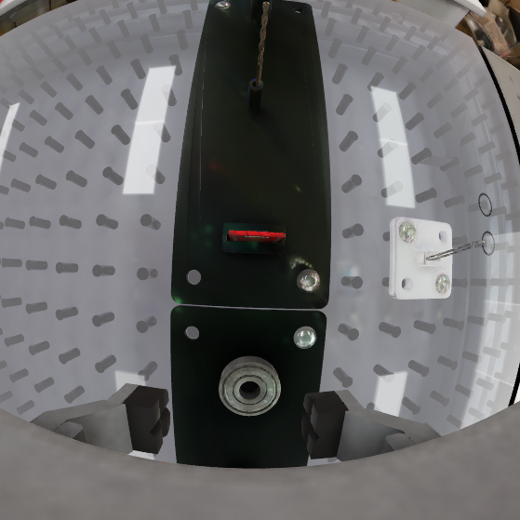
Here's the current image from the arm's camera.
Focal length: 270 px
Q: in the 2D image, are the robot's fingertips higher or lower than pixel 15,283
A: lower
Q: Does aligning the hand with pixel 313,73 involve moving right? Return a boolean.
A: true
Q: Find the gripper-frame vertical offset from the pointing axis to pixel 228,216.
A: up 7.2 cm
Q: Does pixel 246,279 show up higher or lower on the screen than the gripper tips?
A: higher
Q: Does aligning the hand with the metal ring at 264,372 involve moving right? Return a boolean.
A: true
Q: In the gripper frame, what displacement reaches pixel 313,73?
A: right 4.0 cm, then up 15.5 cm, then forward 3.0 cm
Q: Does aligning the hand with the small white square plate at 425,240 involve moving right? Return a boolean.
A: true
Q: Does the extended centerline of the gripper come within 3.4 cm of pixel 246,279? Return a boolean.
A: false
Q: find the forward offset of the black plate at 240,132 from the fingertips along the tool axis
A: approximately 3.0 cm
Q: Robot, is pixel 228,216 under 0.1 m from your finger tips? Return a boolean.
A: true
